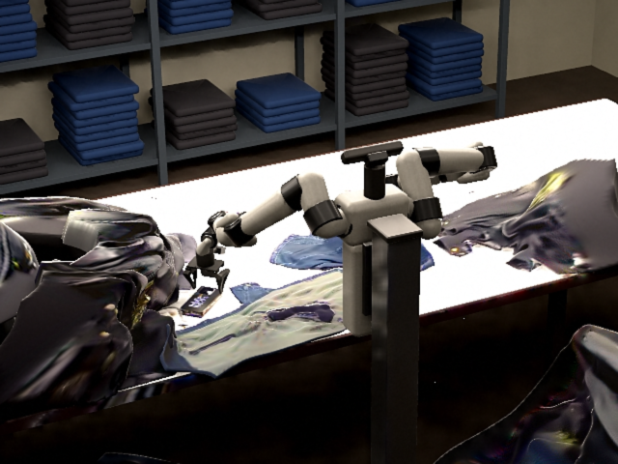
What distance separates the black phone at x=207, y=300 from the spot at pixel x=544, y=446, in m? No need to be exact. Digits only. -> 1.1
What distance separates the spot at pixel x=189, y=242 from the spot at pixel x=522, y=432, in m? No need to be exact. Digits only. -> 1.3
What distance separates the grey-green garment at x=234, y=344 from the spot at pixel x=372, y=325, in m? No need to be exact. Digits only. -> 0.4
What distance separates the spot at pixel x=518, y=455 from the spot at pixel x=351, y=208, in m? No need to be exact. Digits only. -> 1.1
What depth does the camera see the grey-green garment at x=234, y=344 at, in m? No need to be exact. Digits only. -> 4.2
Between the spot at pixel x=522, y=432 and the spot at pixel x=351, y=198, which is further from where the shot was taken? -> spot at pixel x=522, y=432
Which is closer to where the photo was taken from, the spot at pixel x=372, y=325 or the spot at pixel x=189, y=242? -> spot at pixel x=372, y=325
